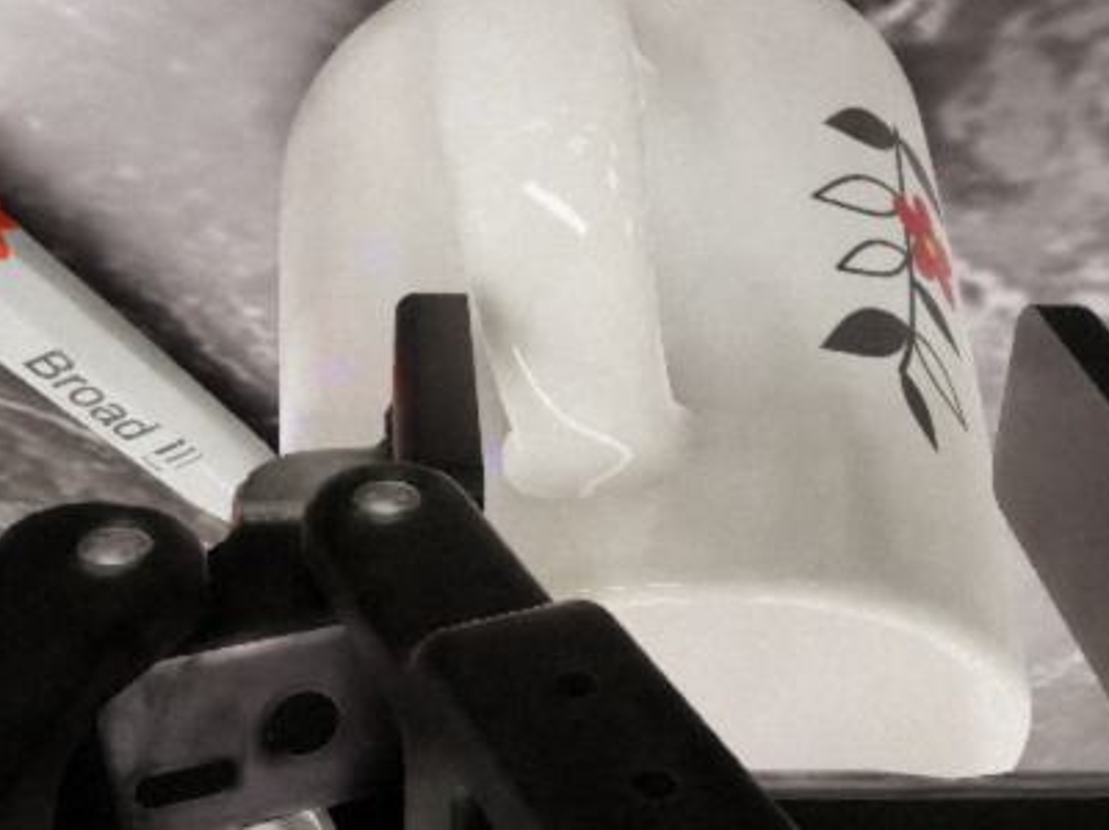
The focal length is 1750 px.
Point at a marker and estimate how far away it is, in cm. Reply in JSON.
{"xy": [23, 322], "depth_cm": 27.7}
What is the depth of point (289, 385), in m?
0.229
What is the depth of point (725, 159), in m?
0.213
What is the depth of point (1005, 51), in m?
0.266
